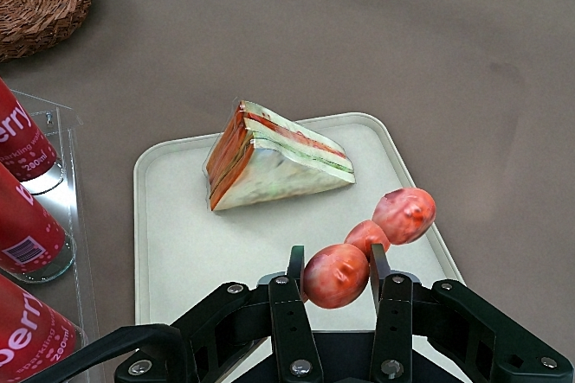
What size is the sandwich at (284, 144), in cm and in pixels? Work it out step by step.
Actual size: about 12.0 cm
Opposite edges: (206, 157), (328, 137)
Size in the image = sqrt((328 - 206)^2 + (157 - 137)^2) = 124 px
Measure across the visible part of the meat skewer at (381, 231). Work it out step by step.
Actual size: about 8.9 cm
Opposite edges: (310, 300), (425, 191)
Size in the image = sqrt((425 - 310)^2 + (300 - 191)^2) = 158 px
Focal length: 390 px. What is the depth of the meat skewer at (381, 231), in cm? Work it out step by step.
Distance = focal length * actual size / size in the image = 390 * 8.9 / 158 = 22.0 cm
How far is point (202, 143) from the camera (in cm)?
41.6
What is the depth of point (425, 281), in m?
0.349
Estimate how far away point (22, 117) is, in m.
0.321
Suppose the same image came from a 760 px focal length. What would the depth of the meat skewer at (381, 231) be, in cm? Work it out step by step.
Distance = focal length * actual size / size in the image = 760 * 8.9 / 158 = 42.8 cm
